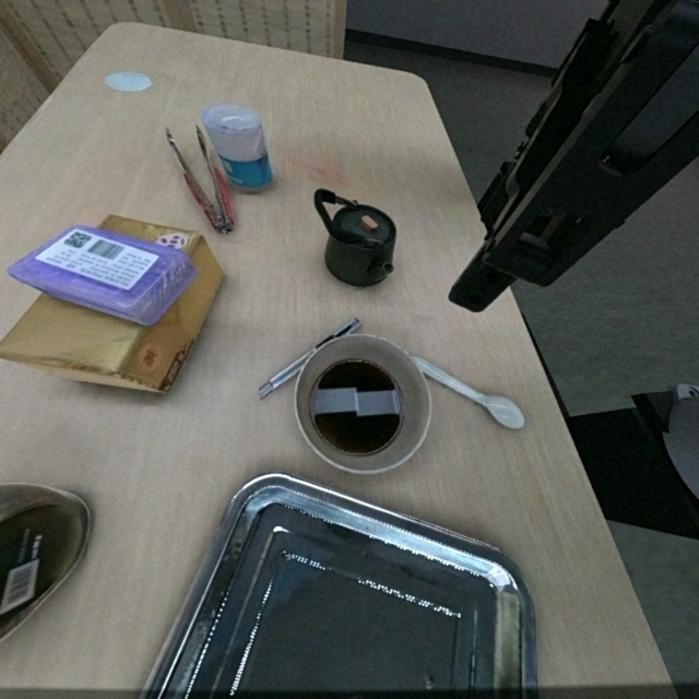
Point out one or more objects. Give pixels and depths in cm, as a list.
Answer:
- black teapot [347,250]: 27.6 cm
- plastic jar [248,173]: 34.2 cm
- white bowl [354,428]: 22.2 cm

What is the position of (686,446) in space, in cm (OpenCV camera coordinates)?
(37.8, 10.8, 26.1)

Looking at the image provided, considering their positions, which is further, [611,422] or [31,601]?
[611,422]

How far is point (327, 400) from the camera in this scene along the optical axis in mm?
230

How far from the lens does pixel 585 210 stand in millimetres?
67

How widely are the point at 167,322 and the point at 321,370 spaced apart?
149 mm

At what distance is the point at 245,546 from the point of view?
0.627 ft

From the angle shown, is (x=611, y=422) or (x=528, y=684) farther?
(x=611, y=422)

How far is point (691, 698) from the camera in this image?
72.3 centimetres

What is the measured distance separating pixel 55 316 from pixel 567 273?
83.68 inches

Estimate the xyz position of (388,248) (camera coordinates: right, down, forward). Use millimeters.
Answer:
(47, -122, 281)

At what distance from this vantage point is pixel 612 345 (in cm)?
128.0

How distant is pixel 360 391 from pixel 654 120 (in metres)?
0.216

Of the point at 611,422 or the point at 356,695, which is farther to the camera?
the point at 611,422

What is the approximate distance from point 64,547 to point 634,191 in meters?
0.350

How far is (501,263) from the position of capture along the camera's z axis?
0.087 metres

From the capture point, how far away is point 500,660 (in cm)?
18.1

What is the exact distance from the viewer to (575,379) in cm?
115.5
